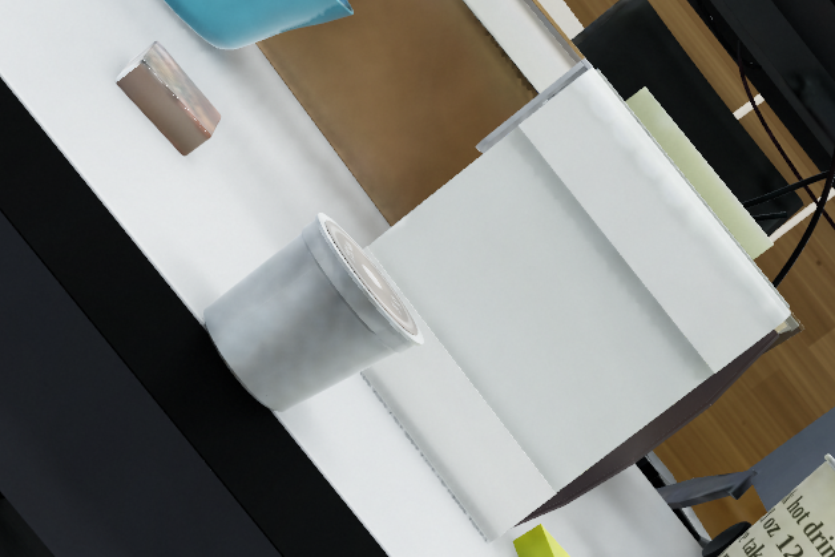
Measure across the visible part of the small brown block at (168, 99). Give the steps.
Real size: about 4.3 cm
Endpoints: (133, 57), (204, 142)
Apparent size = sqrt((204 - 133)^2 + (142 - 57)^2) = 111 px
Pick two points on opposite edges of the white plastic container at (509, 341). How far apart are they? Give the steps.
Real size: about 13.8 cm
Endpoints: (403, 427), (697, 191)
Apparent size = sqrt((697 - 403)^2 + (427 - 191)^2) = 377 px
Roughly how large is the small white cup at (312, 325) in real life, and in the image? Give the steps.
Real size: about 5.3 cm
Endpoints: (242, 385), (380, 270)
Apparent size = sqrt((380 - 242)^2 + (385 - 270)^2) = 180 px
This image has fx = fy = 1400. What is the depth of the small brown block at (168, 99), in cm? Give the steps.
Depth = focal length * real size / apparent size = 1400 * 4.3 / 111 = 54.2 cm
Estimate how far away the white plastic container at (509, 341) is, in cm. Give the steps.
Depth = focal length * real size / apparent size = 1400 * 13.8 / 377 = 51.2 cm
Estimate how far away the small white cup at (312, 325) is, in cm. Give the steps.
Depth = focal length * real size / apparent size = 1400 * 5.3 / 180 = 41.2 cm
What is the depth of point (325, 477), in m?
0.40
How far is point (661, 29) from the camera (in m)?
2.12
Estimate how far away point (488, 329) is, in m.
0.52
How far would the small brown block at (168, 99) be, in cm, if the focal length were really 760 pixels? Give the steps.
Depth = focal length * real size / apparent size = 760 * 4.3 / 111 = 29.4 cm
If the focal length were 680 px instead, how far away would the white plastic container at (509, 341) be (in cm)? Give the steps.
Depth = focal length * real size / apparent size = 680 * 13.8 / 377 = 24.9 cm
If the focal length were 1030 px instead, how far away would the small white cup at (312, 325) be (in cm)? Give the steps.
Depth = focal length * real size / apparent size = 1030 * 5.3 / 180 = 30.3 cm
